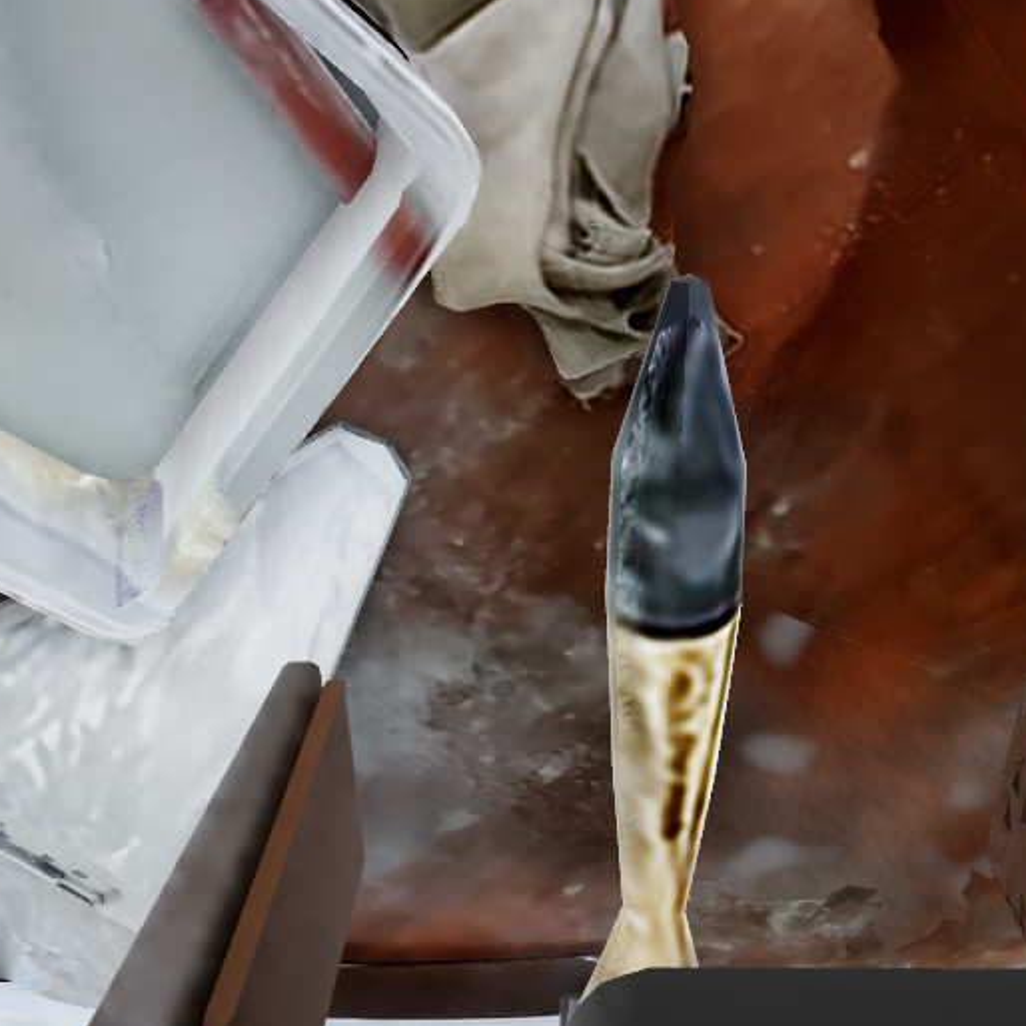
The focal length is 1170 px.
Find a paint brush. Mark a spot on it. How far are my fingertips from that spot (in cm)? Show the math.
Where the fingertips would meet: pixel (678, 768), depth ≈ 12.9 cm
Paint brush: pixel (675, 721), depth ≈ 15.3 cm
Forward = object depth - fingertip depth = 15.3 - 12.9 = 2.4 cm
Right of the fingertips ≈ 0.2 cm
Down from the fingertips ≈ -0.3 cm
Distance = √(forward² + right² + down²) = √(2.4² + 0.2² + (-0.3)²) = 2.4 cm
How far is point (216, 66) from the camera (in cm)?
26.9
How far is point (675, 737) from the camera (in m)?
0.154
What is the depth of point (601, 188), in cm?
28.2
